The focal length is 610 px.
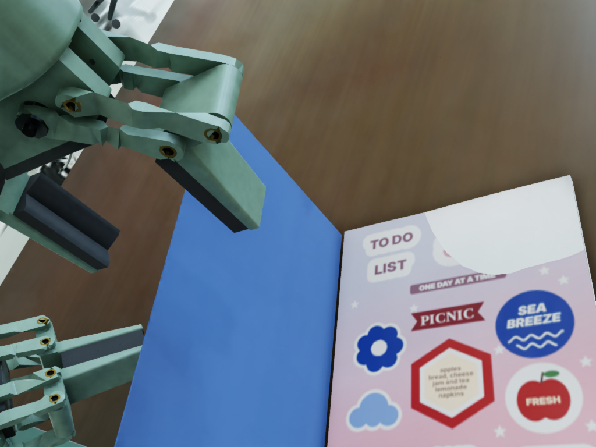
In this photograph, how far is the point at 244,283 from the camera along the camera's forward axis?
323mm

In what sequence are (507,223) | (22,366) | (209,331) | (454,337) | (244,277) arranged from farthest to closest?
1. (22,366)
2. (507,223)
3. (454,337)
4. (244,277)
5. (209,331)

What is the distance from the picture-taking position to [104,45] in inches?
8.05

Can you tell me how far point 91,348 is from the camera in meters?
0.38

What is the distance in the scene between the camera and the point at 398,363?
35.5 cm

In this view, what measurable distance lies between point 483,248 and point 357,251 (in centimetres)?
8.7

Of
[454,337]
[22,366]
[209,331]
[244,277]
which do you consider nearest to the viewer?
[209,331]

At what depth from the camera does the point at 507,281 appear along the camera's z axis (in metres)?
0.35

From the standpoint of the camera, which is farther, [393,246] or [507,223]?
[393,246]

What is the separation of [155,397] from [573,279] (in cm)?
22.4

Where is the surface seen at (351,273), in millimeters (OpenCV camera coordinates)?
(36, 33, 412)

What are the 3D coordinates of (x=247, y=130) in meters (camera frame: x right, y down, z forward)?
(-0.030, -0.055, 0.360)

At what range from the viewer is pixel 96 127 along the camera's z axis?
0.667 feet

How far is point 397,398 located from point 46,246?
0.663 feet

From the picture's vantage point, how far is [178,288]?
277mm

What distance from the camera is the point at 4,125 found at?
213mm

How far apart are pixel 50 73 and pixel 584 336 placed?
0.890 feet

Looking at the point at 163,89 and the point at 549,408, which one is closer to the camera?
the point at 163,89

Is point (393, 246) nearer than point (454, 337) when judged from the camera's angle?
No

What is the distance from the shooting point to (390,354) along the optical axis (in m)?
0.36

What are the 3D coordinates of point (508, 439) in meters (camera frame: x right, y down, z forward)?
(0.103, 0.106, 0.301)

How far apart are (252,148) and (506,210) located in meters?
0.16

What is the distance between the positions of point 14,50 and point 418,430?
0.26 metres
